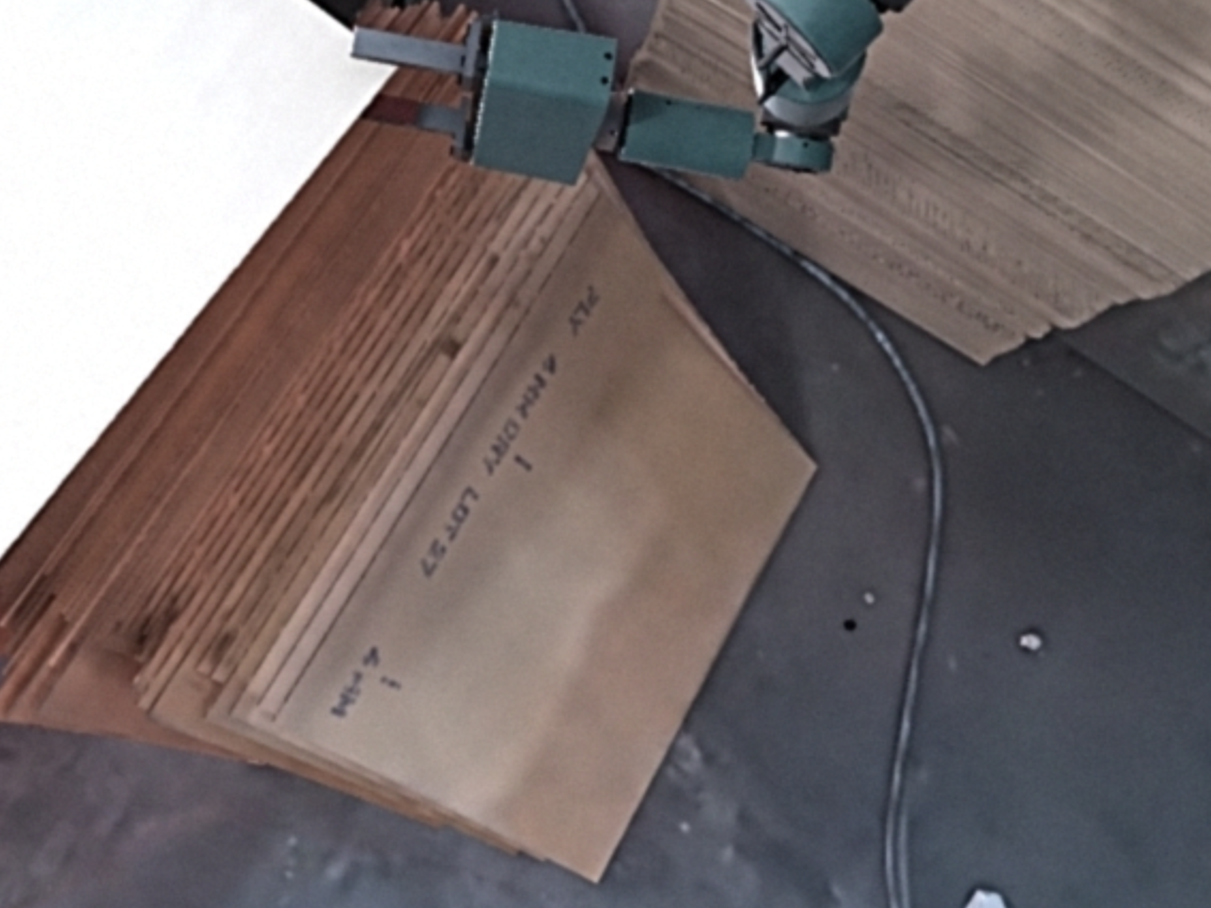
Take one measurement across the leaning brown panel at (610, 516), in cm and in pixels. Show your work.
Real span ≈ 60.1 cm
Edge pixels: (434, 801), (717, 344)
Span in pixels = sqrt((717 - 434)^2 + (801 - 344)^2) = 538 px
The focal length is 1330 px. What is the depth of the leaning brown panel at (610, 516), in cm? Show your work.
Distance from the camera = focal length * real span / span in pixels = 1330 * 60.1 / 538 = 148.6 cm
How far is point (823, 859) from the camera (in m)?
1.694
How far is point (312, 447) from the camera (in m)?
1.175
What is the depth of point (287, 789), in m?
1.609
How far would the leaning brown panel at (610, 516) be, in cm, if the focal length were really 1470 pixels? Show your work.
Distance from the camera = focal length * real span / span in pixels = 1470 * 60.1 / 538 = 164.2 cm
